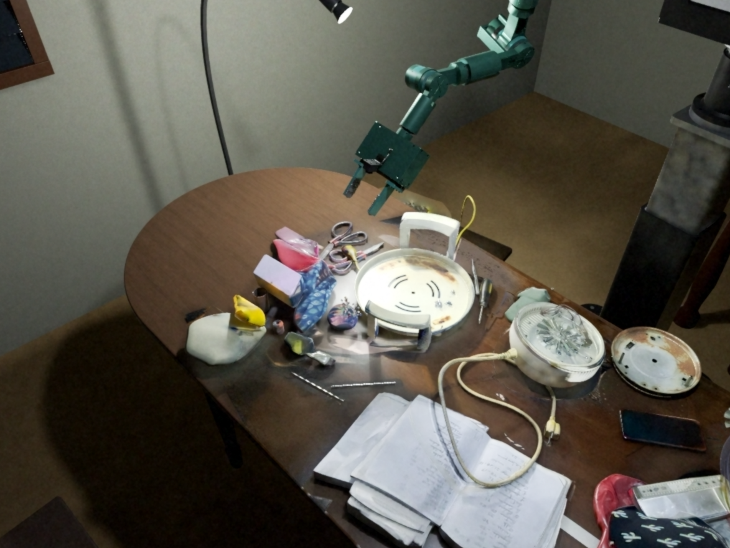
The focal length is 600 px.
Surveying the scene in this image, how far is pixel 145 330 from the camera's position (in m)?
2.42

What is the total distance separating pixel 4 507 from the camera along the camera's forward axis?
187.8cm

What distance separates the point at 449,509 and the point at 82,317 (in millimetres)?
1945

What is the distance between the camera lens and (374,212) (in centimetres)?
132.0

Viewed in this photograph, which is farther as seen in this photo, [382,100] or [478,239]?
[382,100]

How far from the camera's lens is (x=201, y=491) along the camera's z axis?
6.275 feet

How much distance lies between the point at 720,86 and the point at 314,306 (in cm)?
93.0

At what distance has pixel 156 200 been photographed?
243.3 cm

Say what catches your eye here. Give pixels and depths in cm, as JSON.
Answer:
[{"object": "open notebook", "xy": [420, 475], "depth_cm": 109.4}, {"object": "rusty white round plate", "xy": [664, 378], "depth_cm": 127.9}, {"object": "big cream round disc", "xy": [371, 283], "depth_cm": 148.1}, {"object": "cream power cord", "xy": [509, 355], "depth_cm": 125.3}]

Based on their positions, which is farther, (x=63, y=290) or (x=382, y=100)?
(x=382, y=100)

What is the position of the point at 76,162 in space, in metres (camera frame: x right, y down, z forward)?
(-1.028, -0.396, 2.131)

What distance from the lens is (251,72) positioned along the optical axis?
2.42 metres

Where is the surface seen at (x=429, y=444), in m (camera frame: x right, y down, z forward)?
(0.123, 0.327, 1.142)

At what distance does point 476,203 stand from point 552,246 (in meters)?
0.46

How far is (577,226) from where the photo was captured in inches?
113.61

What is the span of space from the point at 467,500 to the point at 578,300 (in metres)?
1.65

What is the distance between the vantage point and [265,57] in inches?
95.58

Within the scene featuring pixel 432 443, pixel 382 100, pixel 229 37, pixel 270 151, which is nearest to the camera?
pixel 432 443
